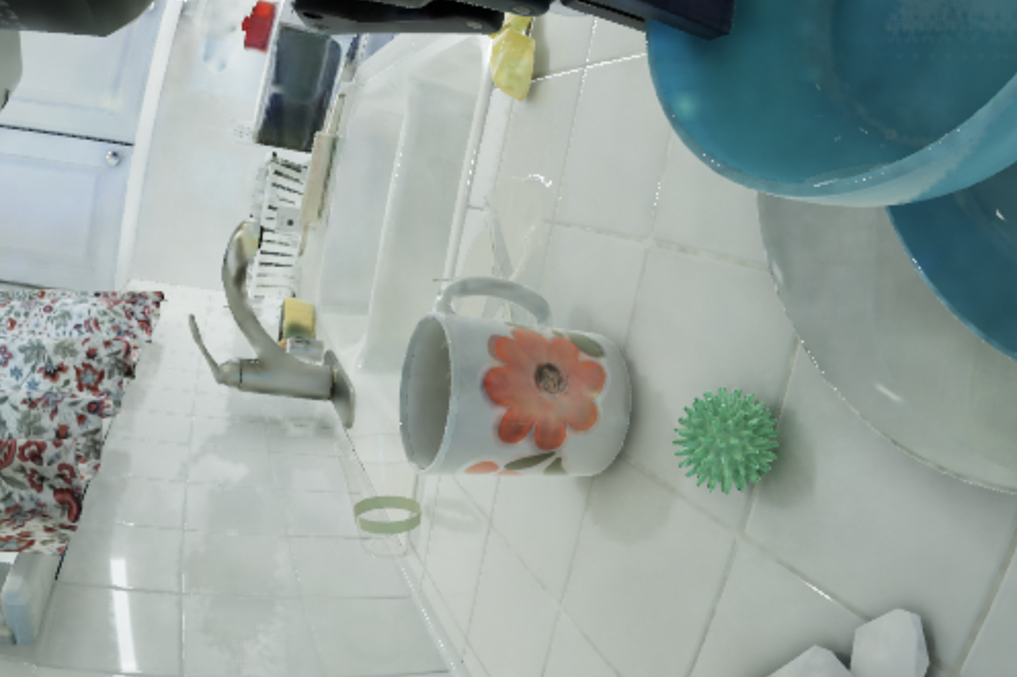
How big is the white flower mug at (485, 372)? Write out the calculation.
Real size ~ 12.4 cm
Edge pixels: (401, 372), (626, 372)
Size in the image = 626 - 401 = 225 px
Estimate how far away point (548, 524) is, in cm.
39.3
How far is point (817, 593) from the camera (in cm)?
21.6
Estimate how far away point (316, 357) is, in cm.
114.3
